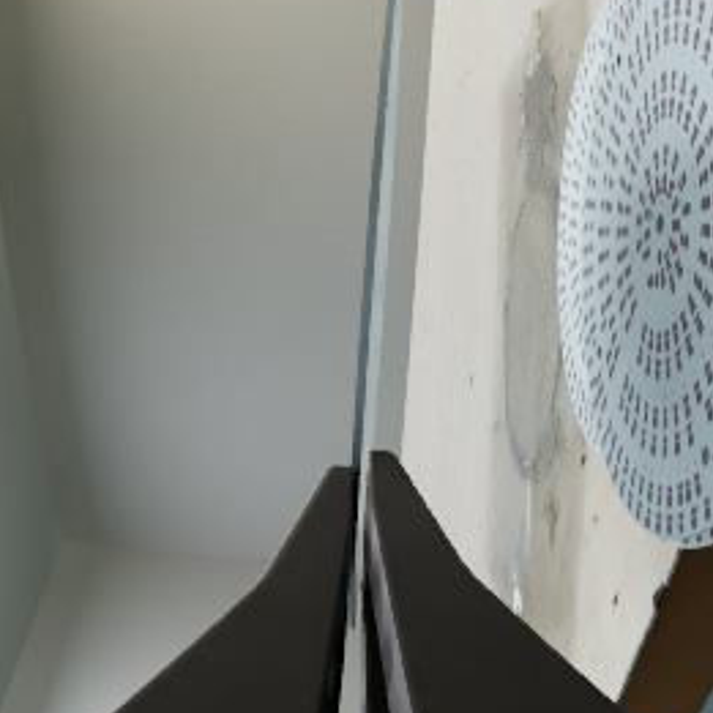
The camera sees the point at 296,564 at a depth of 8 cm.
The nearer to the camera, of the point at 654,676 and the point at 616,162, is the point at 616,162.
The range from the camera to the point at 684,432 is 15 cm.
The point at 345,531 has a depth from the camera of 9 cm.
The range offset of the point at 572,361 beyond the point at 228,684 is 20 cm.
distance from the point at 654,676 to the point at 572,361 is roughly 10 cm
